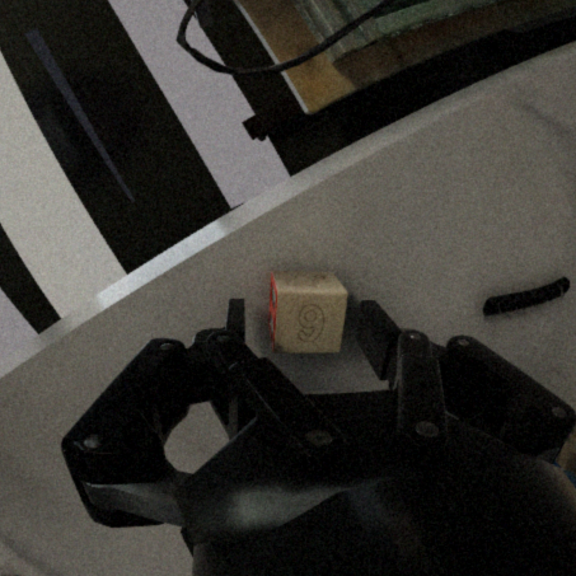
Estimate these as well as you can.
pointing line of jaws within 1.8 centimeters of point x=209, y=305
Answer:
No.
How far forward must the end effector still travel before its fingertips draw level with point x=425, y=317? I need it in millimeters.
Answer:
12 millimeters.
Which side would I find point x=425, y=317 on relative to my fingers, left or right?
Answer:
Right.
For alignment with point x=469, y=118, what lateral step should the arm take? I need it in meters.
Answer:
Right 0.090 meters.
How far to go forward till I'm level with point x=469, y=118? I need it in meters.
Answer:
0.012 meters.
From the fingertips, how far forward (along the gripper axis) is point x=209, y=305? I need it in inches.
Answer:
0.5 inches.
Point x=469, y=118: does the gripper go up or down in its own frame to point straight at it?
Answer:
Up.
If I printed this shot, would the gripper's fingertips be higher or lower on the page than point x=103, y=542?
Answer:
Higher.
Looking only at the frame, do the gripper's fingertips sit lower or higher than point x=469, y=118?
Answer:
Lower.
